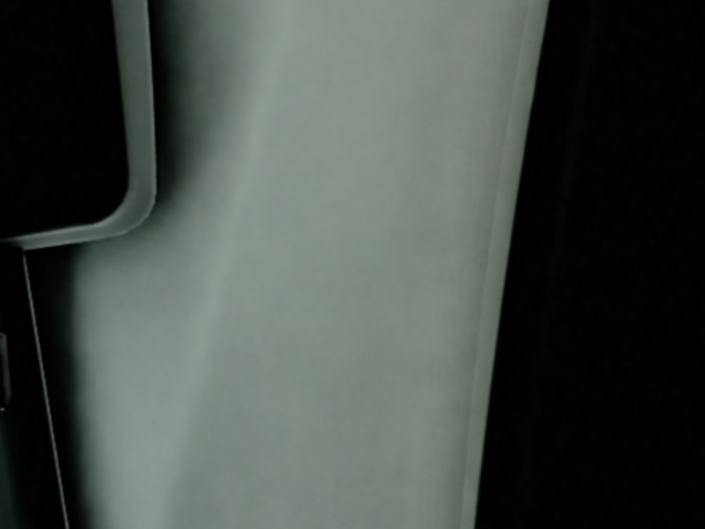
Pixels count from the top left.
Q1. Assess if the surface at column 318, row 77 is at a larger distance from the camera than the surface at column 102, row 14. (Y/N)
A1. Y

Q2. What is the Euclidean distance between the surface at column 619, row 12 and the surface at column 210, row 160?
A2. 4.7 centimetres

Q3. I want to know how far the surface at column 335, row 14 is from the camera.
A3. 15.2 centimetres

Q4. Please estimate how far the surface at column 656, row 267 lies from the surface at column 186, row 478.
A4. 5.3 centimetres

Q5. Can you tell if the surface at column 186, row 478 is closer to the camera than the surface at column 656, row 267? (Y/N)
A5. N

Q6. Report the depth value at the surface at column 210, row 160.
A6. 15.1 centimetres

